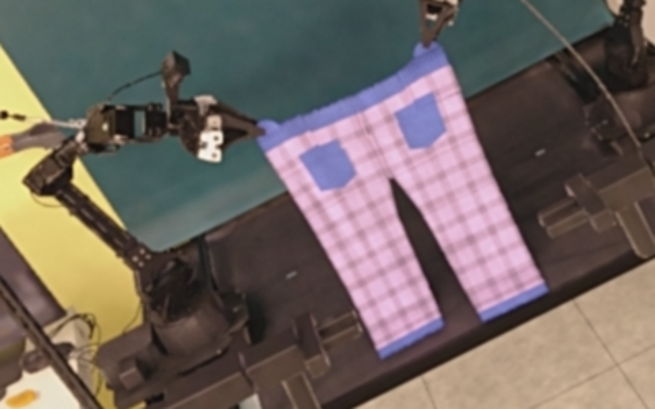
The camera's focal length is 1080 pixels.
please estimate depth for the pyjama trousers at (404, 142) 1.82m.
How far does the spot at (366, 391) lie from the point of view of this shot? 1.82m or so.
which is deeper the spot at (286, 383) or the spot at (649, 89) The spot at (649, 89) is farther.
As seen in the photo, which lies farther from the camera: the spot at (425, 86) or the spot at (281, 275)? The spot at (281, 275), I'd say.
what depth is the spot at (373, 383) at That's 1.82m.
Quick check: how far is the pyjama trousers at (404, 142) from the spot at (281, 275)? 0.50m
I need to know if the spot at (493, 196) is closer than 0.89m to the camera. No
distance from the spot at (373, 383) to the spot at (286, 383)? I'd say 0.40m.
